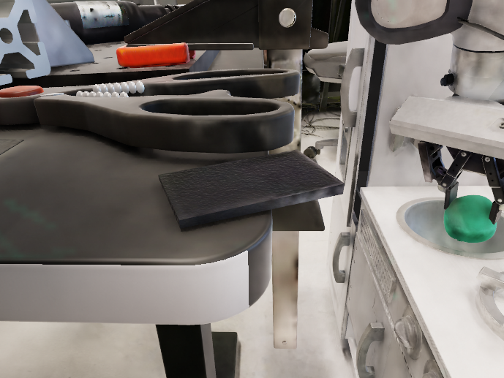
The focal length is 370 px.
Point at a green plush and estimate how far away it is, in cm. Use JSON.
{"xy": [456, 217], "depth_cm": 48.4}
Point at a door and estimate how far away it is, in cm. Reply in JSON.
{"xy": [350, 133], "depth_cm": 67.3}
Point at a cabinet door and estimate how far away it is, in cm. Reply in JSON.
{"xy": [369, 319], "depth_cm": 61.3}
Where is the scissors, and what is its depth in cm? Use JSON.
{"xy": [246, 116], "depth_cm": 10.1}
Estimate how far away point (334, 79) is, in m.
1.59
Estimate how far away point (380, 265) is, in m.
0.54
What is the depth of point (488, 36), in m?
0.34
